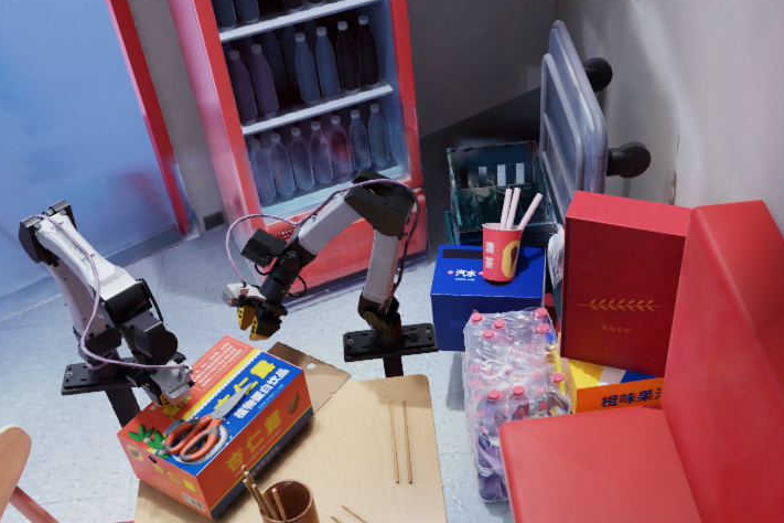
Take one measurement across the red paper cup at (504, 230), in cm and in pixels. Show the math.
True span ≈ 26.8 cm
Opposite edges: (487, 279), (520, 189)
Span in pixels = √((520 - 487)² + (279 - 189)²) = 96 px
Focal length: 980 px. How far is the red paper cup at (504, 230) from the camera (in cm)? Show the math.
Distance from the camera = focal length · true span / span in pixels = 980 · 26.8 / 96 = 273.6 cm
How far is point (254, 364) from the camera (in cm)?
200.9
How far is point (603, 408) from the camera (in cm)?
252.1
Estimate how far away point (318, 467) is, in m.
1.998
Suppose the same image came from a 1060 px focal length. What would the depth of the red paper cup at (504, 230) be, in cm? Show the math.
Distance from the camera = focal length · true span / span in pixels = 1060 · 26.8 / 96 = 295.9 cm
